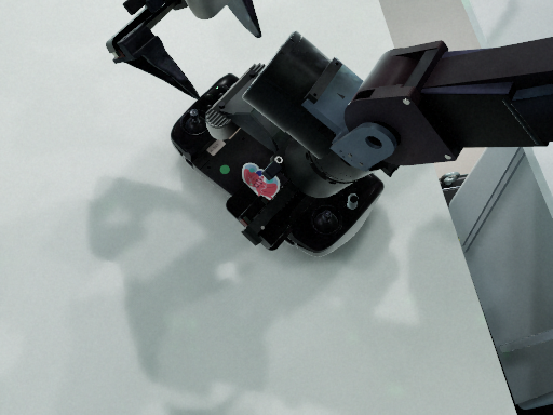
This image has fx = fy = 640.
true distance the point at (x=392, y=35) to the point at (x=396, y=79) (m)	1.32
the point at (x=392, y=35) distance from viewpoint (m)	1.64
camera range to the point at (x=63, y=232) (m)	0.65
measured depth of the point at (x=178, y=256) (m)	0.64
